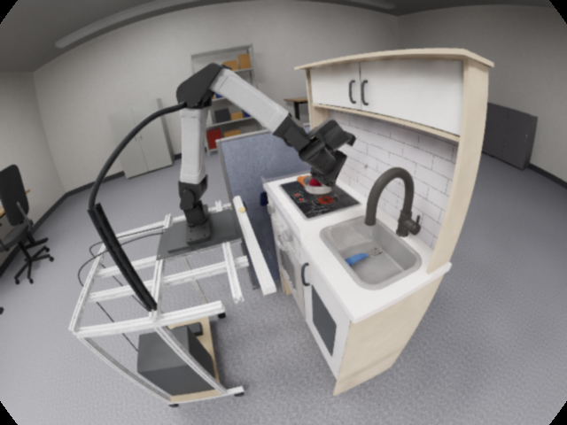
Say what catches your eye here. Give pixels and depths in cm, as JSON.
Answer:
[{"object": "cupboard door", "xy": [424, 88], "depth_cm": 33.0}, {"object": "toy oven door", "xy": [293, 264], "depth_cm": 77.8}]

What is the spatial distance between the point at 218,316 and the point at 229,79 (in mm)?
1073

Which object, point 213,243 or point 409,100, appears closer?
point 409,100

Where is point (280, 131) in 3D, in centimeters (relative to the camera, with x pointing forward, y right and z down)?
(49.5, -0.7, -17.8)

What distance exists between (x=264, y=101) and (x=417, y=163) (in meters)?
0.379

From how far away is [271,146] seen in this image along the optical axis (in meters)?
0.944

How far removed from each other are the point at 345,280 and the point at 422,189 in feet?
0.930

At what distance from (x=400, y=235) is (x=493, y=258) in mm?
1312

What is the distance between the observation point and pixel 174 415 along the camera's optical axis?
646mm

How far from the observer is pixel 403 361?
2.567 ft

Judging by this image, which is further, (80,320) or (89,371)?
(89,371)

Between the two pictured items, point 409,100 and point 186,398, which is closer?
point 409,100

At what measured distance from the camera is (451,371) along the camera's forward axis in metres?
0.667

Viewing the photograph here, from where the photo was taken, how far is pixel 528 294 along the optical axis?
0.811 meters

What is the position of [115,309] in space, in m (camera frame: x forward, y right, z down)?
(1.153, -1.083, 0.626)

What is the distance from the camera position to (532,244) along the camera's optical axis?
111.4cm

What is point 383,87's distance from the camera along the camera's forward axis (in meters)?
0.432

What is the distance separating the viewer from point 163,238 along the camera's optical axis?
25.65 inches
